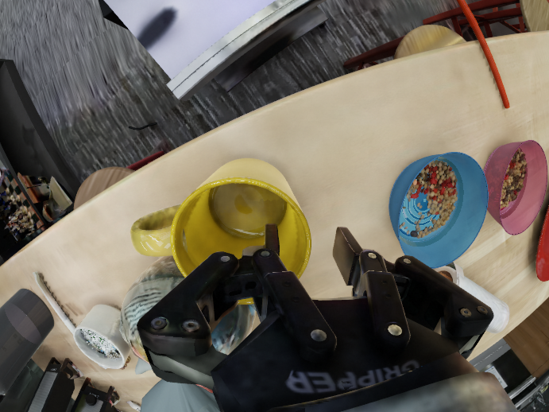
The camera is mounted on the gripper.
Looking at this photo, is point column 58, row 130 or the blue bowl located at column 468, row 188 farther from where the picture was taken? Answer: point column 58, row 130
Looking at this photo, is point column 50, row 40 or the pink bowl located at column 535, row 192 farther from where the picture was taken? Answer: point column 50, row 40
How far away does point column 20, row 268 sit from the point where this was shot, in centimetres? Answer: 27 cm
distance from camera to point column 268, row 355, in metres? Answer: 0.07 m
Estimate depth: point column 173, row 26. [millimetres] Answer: 336 mm
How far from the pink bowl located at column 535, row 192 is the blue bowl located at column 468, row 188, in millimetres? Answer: 145 mm
